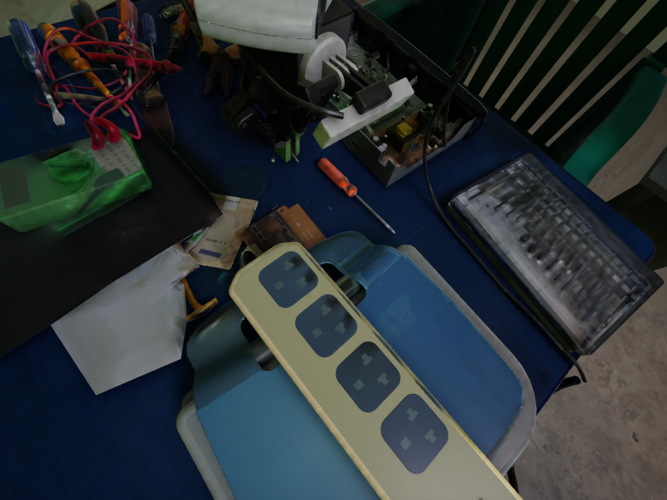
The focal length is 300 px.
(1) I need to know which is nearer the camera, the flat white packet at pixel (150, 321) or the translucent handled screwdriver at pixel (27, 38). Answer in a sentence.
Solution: In this photo, of the flat white packet at pixel (150, 321) and the translucent handled screwdriver at pixel (27, 38), the one closer to the camera is the flat white packet.
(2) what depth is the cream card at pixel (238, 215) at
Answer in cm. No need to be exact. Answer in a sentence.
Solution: The camera depth at the cream card at pixel (238, 215) is 33 cm.
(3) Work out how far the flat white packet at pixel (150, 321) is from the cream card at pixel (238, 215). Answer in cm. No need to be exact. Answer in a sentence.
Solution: The 3D distance between the flat white packet at pixel (150, 321) and the cream card at pixel (238, 215) comes to 13 cm.
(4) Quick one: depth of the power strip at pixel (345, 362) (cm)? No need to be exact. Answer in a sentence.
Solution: The distance between the camera and the power strip at pixel (345, 362) comes out to 20 cm.
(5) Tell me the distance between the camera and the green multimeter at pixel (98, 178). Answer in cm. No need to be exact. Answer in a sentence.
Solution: Seen from the camera, the green multimeter at pixel (98, 178) lies at a depth of 30 cm.
